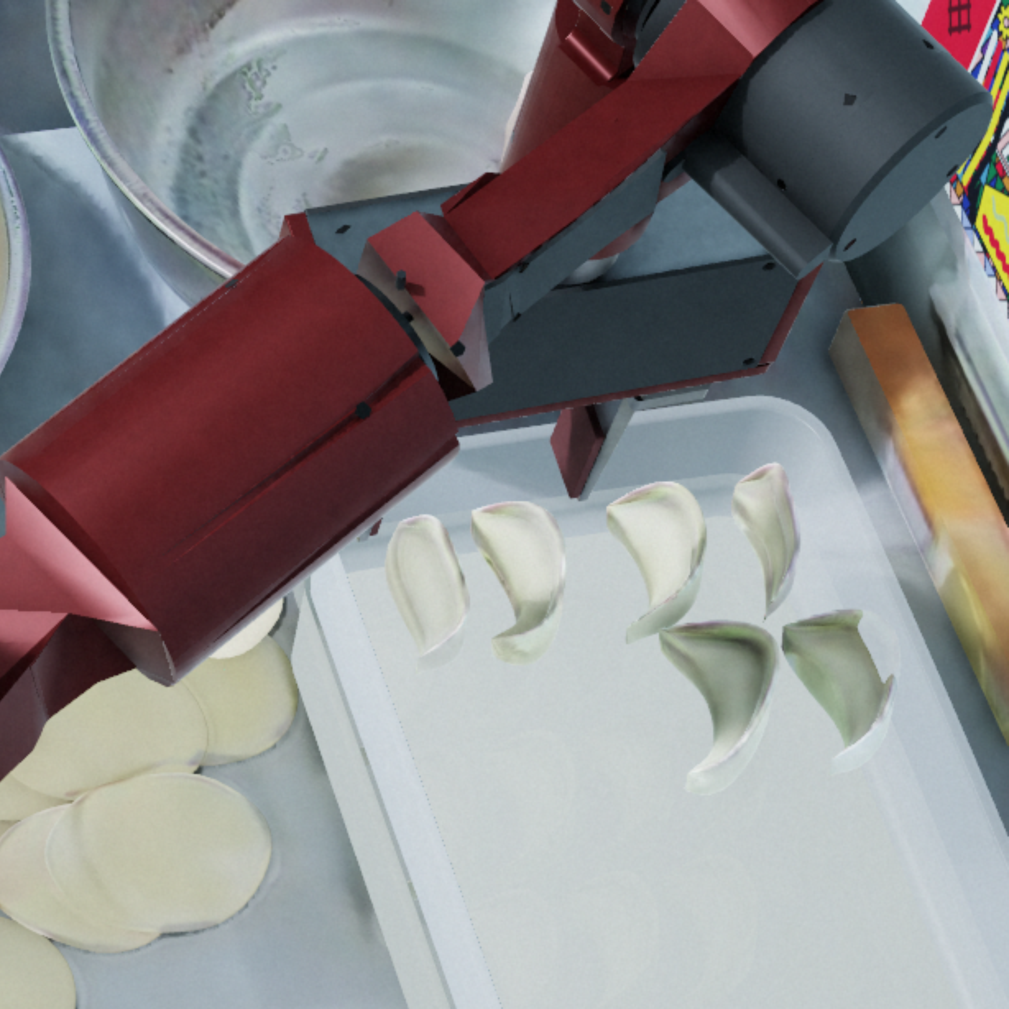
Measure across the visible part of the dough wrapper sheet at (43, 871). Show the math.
Real size ≈ 5.6 cm
Edge pixels: (12, 826), (100, 953)
Size in pixels = √((100 − 12)² + (953 − 826)²) = 155 px
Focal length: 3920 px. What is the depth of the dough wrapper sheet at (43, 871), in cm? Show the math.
Distance from the camera = focal length × real size ÷ size in pixels = 3920 × 5.6 ÷ 155 = 141.6 cm
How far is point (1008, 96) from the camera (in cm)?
147.1
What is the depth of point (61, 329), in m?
1.488
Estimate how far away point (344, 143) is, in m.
1.565
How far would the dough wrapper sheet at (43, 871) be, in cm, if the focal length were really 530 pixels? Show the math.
Distance from the camera = focal length × real size ÷ size in pixels = 530 × 5.6 ÷ 155 = 19.1 cm
